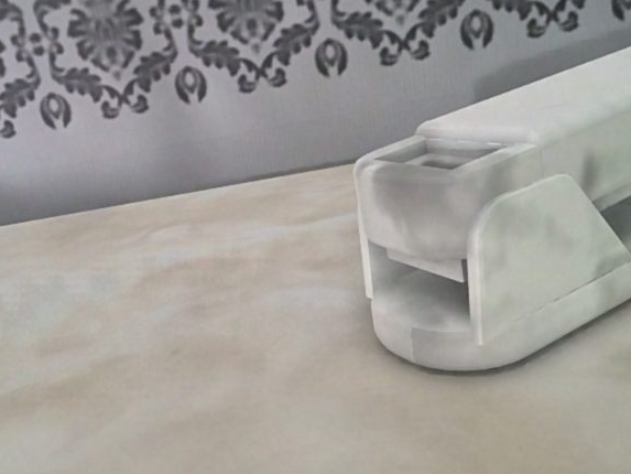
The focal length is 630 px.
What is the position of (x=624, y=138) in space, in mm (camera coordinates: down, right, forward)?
(-16, 50, 108)

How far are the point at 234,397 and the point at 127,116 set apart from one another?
19.0cm

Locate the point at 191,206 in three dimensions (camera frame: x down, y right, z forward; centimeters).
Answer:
(-1.1, -4.7, 23.5)

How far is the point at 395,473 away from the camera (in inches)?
3.30

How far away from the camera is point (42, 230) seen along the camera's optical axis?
23.8 cm

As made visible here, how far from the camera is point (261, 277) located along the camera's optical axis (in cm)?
15.6

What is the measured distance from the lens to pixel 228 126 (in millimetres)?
269

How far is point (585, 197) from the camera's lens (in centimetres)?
10.5

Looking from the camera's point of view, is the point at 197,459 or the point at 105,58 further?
the point at 105,58

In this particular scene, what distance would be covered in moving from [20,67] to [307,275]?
18.0 centimetres

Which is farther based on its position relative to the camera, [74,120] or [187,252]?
[74,120]

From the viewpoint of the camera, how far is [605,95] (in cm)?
10.8

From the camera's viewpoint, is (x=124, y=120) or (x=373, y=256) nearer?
(x=373, y=256)

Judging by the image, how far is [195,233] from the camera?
20.1 centimetres

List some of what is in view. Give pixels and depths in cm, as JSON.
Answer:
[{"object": "white stapler", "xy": [494, 209], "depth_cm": 9.4}]

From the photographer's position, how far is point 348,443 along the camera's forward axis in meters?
0.091

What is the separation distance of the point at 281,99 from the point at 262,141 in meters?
0.019

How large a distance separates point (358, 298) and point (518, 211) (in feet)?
0.158
